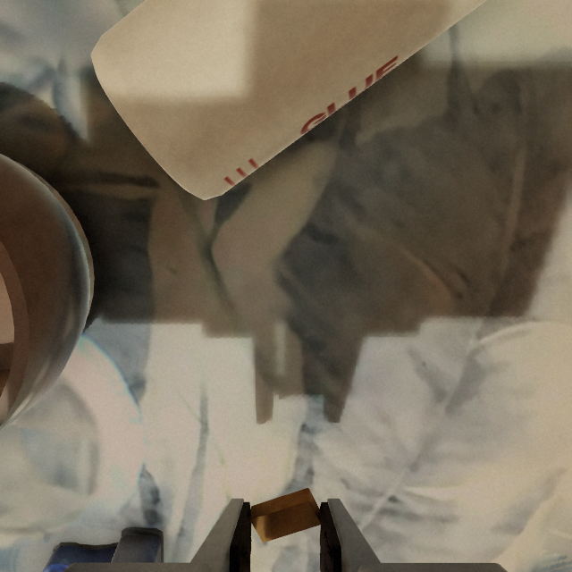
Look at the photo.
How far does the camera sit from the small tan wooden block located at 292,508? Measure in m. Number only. 0.165
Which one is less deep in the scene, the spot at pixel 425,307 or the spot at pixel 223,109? spot at pixel 223,109
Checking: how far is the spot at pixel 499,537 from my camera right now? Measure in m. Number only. 0.256
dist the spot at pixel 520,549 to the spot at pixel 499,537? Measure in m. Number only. 0.013
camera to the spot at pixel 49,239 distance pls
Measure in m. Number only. 0.165
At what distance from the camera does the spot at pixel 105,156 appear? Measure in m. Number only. 0.212
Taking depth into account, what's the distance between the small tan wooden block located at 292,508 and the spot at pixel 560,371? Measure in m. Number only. 0.141
